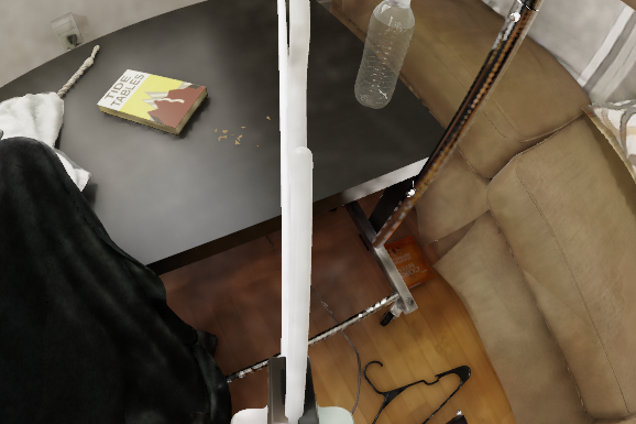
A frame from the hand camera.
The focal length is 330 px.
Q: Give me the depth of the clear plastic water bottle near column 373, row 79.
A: 44.1 centimetres.
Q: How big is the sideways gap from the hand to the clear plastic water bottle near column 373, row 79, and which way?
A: 14.0 centimetres right.
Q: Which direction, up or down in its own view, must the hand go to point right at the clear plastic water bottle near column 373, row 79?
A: Up.
